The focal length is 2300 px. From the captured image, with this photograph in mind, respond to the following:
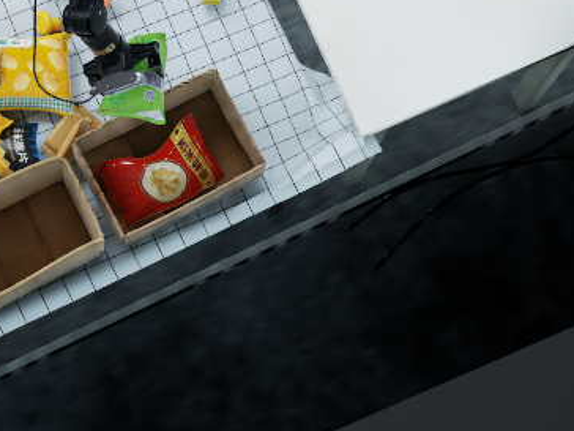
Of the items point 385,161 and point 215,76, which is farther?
point 385,161

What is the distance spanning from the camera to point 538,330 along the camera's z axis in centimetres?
523.2

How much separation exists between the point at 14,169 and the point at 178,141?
32.2cm

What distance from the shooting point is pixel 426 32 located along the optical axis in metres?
4.492

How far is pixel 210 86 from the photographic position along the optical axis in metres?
4.476

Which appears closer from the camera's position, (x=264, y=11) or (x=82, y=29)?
(x=82, y=29)

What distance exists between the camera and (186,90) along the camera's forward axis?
4412 mm

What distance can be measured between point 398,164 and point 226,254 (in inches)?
17.60

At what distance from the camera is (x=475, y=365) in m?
5.208

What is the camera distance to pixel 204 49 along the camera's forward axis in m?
4.522

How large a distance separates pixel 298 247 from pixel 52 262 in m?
1.086

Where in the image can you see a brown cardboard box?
(49, 223)

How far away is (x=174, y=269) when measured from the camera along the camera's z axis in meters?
5.200

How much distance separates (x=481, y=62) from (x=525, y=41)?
98mm

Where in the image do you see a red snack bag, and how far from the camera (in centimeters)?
(161, 176), 436.6 centimeters

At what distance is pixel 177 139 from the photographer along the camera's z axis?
4.390 meters

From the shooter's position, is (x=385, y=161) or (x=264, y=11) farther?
(x=385, y=161)

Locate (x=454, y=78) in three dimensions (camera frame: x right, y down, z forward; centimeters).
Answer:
(32.7, -26.7, 447.9)

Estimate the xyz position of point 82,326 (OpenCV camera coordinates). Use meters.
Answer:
(-0.457, 0.247, 5.163)
